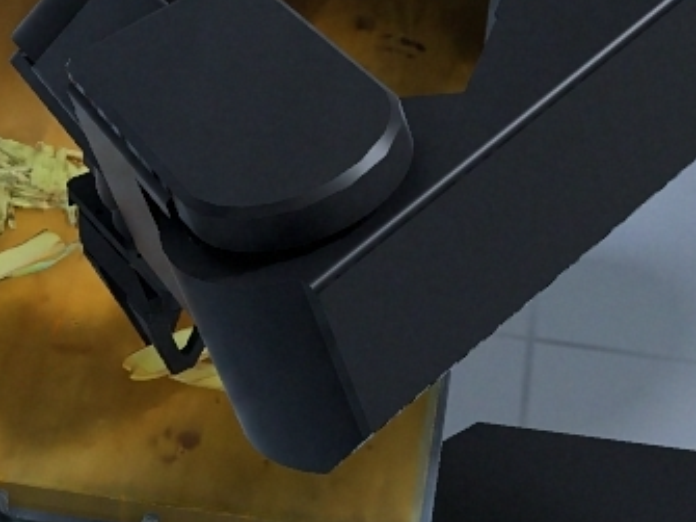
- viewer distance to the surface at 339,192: 61.4 cm
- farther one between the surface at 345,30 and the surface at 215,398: the surface at 345,30
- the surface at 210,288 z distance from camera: 62.8 cm
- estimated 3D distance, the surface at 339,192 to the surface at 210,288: 5.3 cm
